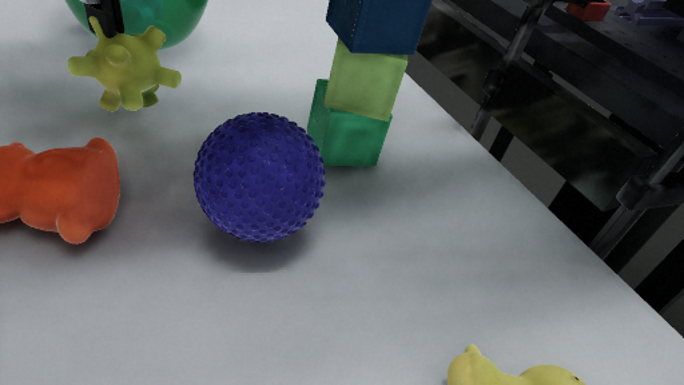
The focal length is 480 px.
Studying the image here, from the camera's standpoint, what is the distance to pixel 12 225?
11.89 inches

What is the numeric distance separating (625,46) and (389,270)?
12.33 inches

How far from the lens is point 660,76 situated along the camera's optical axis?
0.421 meters

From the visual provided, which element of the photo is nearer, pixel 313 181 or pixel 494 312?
pixel 313 181

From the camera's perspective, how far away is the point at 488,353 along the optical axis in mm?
308

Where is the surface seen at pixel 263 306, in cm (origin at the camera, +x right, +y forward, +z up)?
(-4.8, 29.8, -7.0)

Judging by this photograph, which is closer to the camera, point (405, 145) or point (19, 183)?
point (19, 183)

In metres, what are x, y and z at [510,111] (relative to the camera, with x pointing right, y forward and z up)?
(0.171, 0.489, 0.082)

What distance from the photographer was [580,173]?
43.3 centimetres

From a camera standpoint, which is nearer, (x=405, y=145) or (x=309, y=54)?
(x=405, y=145)

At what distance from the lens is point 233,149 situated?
282 millimetres

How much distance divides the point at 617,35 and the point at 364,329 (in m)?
0.382

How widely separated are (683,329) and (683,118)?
1.372 metres

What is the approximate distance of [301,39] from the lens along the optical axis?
1.971 ft

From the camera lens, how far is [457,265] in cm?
36.2

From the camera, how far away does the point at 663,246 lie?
5.668ft

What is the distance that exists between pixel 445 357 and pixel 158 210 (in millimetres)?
215
